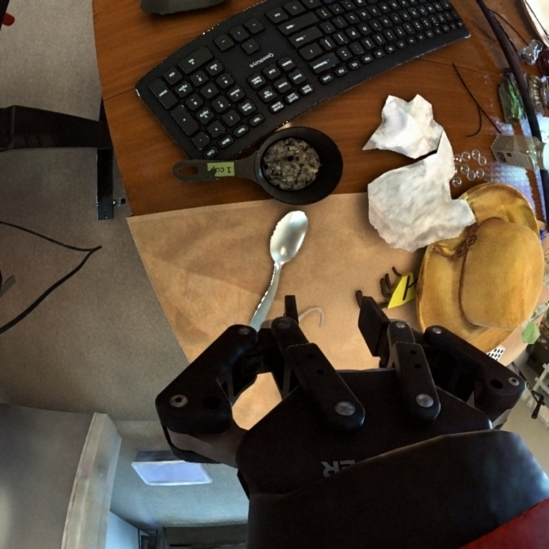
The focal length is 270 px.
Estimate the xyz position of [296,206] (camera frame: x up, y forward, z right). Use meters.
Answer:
(0.079, 0.313, 0.026)

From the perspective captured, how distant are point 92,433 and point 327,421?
1.89 m

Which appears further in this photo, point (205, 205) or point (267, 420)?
point (205, 205)

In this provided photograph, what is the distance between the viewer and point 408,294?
38.6 cm

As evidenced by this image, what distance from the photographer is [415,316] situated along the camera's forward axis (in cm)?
42.9

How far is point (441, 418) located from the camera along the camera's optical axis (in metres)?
0.07

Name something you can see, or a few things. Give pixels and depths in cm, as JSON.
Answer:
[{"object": "clear jar", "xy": [509, 150], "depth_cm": 28.4}, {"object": "green packet", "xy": [505, 94], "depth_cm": 26.8}, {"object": "dark container", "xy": [288, 166], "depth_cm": 27.8}, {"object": "long dark rod", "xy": [527, 104], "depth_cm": 26.2}, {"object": "silver spoon", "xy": [290, 238], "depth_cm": 32.5}, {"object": "white crumpled paper", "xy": [411, 219], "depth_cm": 30.3}]

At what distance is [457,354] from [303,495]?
0.10 metres

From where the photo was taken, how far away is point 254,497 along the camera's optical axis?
48 millimetres

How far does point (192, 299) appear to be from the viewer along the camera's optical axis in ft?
1.11

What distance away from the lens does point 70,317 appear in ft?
3.58

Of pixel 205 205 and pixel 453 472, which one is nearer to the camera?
pixel 453 472

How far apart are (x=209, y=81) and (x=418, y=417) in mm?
306

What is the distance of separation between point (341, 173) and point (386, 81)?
0.15 m

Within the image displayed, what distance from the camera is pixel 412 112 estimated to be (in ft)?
0.86

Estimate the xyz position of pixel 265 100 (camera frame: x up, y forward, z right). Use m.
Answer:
(0.175, 0.236, -0.009)

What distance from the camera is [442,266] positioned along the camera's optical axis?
34.3 cm

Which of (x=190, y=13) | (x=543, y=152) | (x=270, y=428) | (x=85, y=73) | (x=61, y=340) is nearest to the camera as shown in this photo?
(x=270, y=428)
